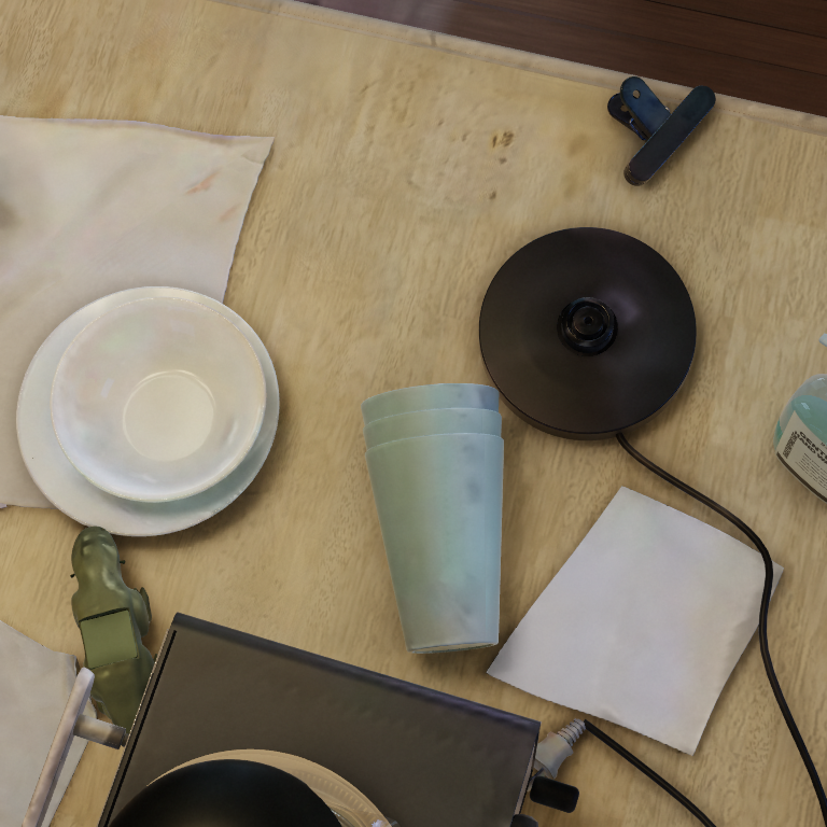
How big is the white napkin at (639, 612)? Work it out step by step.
Actual size ≈ 14.4 cm
Edge pixels: (589, 714), (688, 515)
Size in pixels = √((688 − 589)² + (714 − 515)²) = 222 px
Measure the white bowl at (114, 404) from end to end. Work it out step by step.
Actual size ≈ 13.8 cm
Edge pixels: (81, 475), (234, 323)
Size in pixels = √((234 − 81)² + (475 − 323)²) = 216 px
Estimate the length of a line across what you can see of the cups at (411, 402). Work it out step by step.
Actual size ≈ 8.7 cm
Edge pixels: (360, 408), (498, 394)
Size in pixels = √((498 − 360)² + (408 − 394)²) = 139 px
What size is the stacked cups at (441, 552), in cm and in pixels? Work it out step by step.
Actual size ≈ 13.1 cm
Edge pixels: (433, 435), (448, 651)
Size in pixels = √((448 − 433)² + (651 − 435)²) = 217 px
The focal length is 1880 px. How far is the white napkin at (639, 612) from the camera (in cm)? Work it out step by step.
Distance from the camera = focal length × actual size / size in pixels = 1880 × 14.4 / 222 = 121.9 cm
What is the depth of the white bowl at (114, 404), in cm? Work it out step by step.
Distance from the camera = focal length × actual size / size in pixels = 1880 × 13.8 / 216 = 120.1 cm
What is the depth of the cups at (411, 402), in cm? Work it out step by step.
Distance from the camera = focal length × actual size / size in pixels = 1880 × 8.7 / 139 = 117.7 cm
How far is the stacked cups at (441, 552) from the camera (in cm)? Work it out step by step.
Distance from the camera = focal length × actual size / size in pixels = 1880 × 13.1 / 217 = 113.5 cm
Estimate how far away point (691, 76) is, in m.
2.320
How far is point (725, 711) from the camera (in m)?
1.172
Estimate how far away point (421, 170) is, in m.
1.298
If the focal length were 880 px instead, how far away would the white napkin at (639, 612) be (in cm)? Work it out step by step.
Distance from the camera = focal length × actual size / size in pixels = 880 × 14.4 / 222 = 57.1 cm
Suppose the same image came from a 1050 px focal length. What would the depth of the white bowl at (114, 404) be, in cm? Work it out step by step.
Distance from the camera = focal length × actual size / size in pixels = 1050 × 13.8 / 216 = 67.1 cm
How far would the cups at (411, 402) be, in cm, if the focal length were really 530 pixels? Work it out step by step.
Distance from the camera = focal length × actual size / size in pixels = 530 × 8.7 / 139 = 33.2 cm
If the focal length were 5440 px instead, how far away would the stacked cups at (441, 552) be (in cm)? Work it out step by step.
Distance from the camera = focal length × actual size / size in pixels = 5440 × 13.1 / 217 = 328.4 cm
